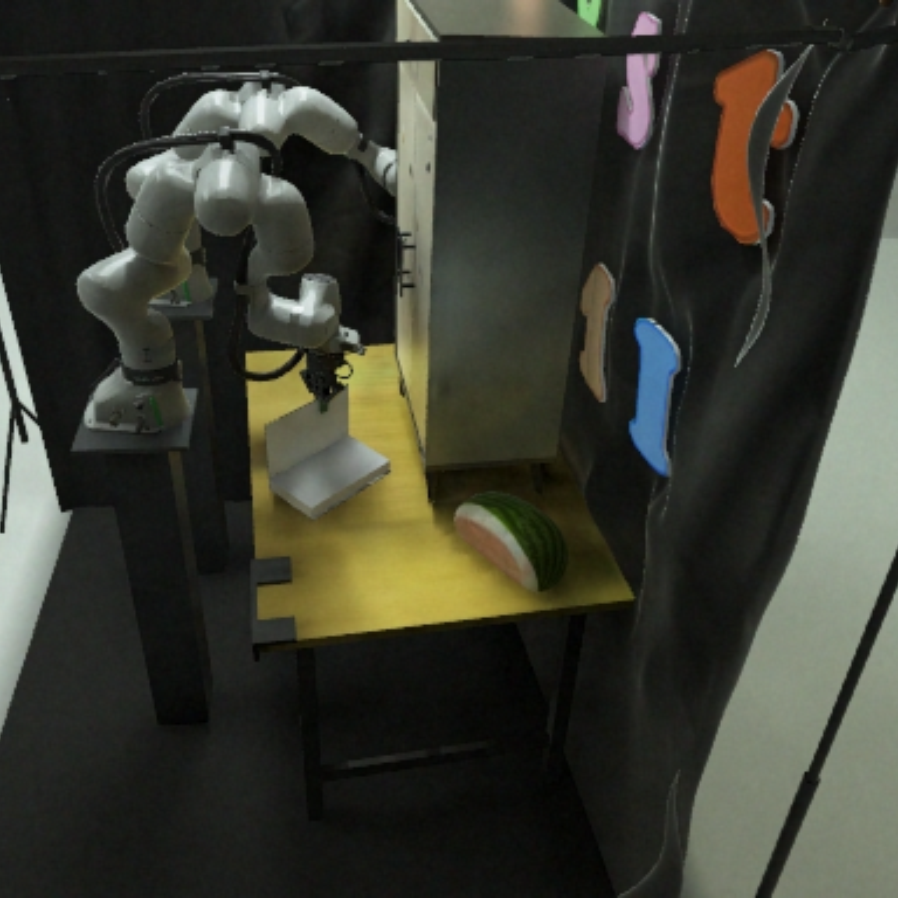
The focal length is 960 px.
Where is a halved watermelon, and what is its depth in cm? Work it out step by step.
Pixel: (529, 555)
Opposite edges: (469, 498), (563, 575)
Apparent size = √((563 − 469)² + (575 − 498)²) = 122 px
Physical size ≈ 27.4 cm
Distance = focal length × physical size / apparent size = 960 × 27.4 / 122 = 215.6 cm
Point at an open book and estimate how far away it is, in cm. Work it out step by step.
Pixel: (312, 447)
Opposite edges: (294, 411), (343, 501)
Apparent size = √((343 − 294)² + (501 − 411)²) = 102 px
Physical size ≈ 24.4 cm
Distance = focal length × physical size / apparent size = 960 × 24.4 / 102 = 229.6 cm
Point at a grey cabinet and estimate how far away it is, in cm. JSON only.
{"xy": [480, 302], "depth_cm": 200.4}
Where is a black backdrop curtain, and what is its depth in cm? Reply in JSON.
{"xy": [754, 160], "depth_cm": 102.2}
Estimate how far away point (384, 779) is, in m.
2.526
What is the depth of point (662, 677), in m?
1.919
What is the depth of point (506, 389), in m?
2.143
